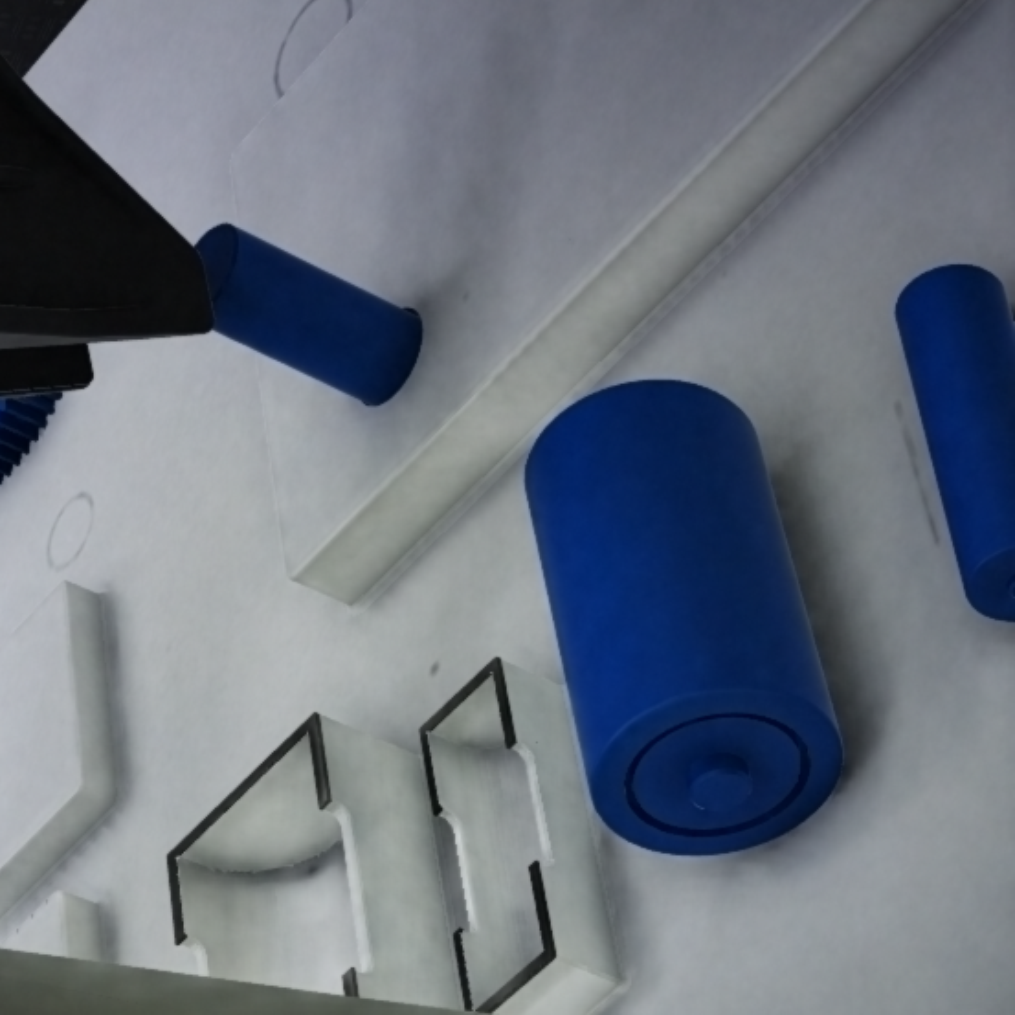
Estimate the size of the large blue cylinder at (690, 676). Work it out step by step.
Actual span ~ 6.5 cm
Opposite edges: (611, 387), (739, 851)
Span in pixels = sqrt((739 - 611)**2 + (851 - 387)**2) = 481 px
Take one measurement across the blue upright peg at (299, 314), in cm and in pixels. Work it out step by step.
Actual span ~ 1.6 cm
Opposite edges: (277, 361), (322, 269)
Span in pixels = sqrt((322 - 277)**2 + (361 - 269)**2) = 102 px
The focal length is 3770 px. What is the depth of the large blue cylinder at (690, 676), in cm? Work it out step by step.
Depth = focal length * actual span / span in pixels = 3770 * 6.5 / 481 = 50.9 cm
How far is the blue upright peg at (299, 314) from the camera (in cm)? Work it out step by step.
Depth = focal length * actual span / span in pixels = 3770 * 1.6 / 102 = 59.1 cm
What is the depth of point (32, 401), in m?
0.722
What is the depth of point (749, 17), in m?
0.550
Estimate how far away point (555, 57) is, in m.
0.591
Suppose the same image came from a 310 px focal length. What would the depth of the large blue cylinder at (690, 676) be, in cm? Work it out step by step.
Depth = focal length * actual span / span in pixels = 310 * 6.5 / 481 = 4.2 cm
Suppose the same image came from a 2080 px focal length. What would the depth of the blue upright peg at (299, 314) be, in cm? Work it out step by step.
Depth = focal length * actual span / span in pixels = 2080 * 1.6 / 102 = 32.6 cm
